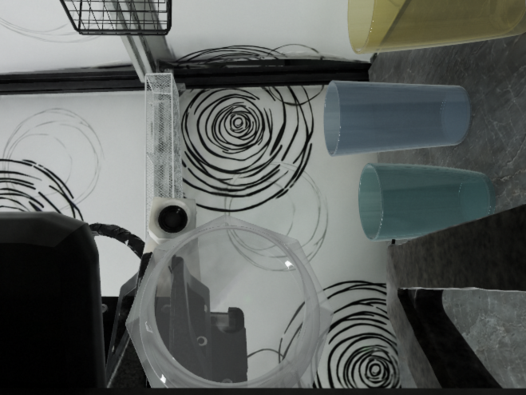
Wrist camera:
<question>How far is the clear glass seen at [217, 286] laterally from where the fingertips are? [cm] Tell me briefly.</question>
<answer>0.3 cm to the right, more or less.</answer>
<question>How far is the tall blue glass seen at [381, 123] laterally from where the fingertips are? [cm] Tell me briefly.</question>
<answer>16.0 cm to the right, more or less.</answer>
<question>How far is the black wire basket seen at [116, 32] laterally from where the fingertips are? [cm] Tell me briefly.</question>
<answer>10.2 cm to the left, more or less.</answer>
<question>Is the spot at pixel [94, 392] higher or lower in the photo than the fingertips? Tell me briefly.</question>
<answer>The spot at pixel [94, 392] is lower in the photo.</answer>
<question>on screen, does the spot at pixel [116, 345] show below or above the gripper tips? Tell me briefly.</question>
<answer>In the photo, the spot at pixel [116, 345] is below the gripper tips.</answer>
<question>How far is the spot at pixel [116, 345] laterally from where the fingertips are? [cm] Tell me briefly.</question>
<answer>5.6 cm to the left, more or less.</answer>
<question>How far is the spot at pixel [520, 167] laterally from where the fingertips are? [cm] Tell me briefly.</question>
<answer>25.9 cm to the right, more or less.</answer>
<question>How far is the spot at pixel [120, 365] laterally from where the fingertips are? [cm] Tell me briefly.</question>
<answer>4.9 cm to the left, more or less.</answer>
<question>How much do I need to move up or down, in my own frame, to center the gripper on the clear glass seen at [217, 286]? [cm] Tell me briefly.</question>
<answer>Offset is 1.7 cm down.</answer>
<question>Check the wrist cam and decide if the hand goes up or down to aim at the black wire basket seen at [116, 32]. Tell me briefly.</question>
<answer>Direction: up.</answer>
